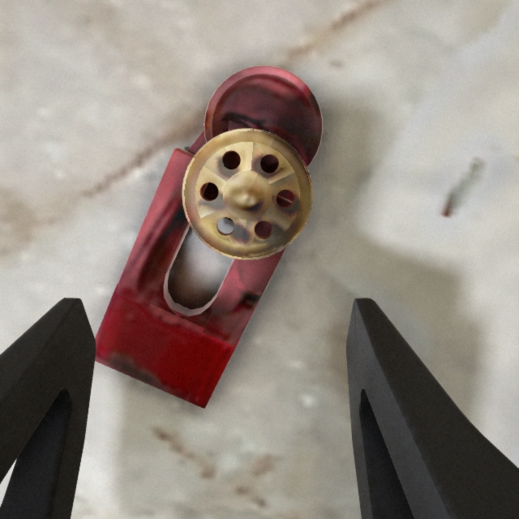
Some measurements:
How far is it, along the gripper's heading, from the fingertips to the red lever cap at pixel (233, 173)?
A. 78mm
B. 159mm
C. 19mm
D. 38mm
D
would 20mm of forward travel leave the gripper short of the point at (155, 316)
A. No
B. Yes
B
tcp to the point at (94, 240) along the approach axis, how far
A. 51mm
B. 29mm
A
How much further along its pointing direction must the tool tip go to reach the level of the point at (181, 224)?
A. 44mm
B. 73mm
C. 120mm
A
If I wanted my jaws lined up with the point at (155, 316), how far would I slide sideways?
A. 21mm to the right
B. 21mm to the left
B
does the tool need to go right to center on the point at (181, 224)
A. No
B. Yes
A
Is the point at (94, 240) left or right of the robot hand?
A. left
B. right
A
